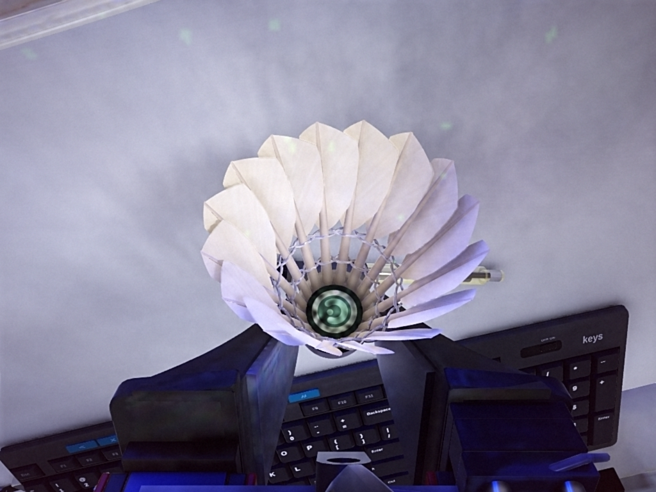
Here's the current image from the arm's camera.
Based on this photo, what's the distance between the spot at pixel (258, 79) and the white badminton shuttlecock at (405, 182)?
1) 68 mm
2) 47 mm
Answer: 1) 68 mm
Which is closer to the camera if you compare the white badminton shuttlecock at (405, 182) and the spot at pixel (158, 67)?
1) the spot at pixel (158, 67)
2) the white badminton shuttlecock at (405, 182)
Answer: 2) the white badminton shuttlecock at (405, 182)
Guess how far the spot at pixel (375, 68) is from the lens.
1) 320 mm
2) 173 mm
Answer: 2) 173 mm
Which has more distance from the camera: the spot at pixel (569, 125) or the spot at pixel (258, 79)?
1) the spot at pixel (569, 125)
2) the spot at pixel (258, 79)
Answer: 1) the spot at pixel (569, 125)
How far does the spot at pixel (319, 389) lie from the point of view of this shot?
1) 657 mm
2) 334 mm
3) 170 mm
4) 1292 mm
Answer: 2) 334 mm
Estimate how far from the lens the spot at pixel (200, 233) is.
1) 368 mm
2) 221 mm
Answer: 2) 221 mm
